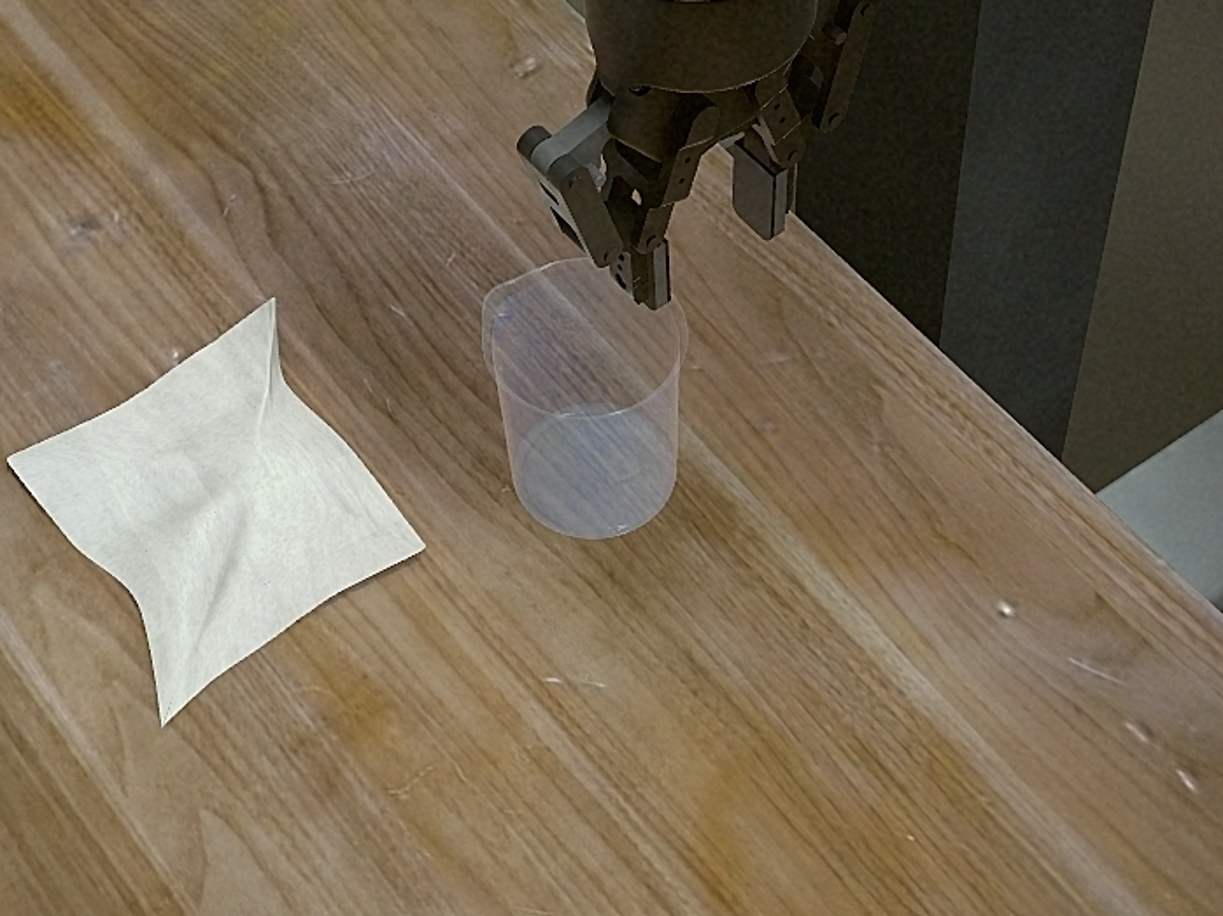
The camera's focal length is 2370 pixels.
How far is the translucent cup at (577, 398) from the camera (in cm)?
91.4
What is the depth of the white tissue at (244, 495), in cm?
101.2
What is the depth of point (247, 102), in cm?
114.7
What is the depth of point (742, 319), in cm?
102.9
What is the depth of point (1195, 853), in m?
0.857
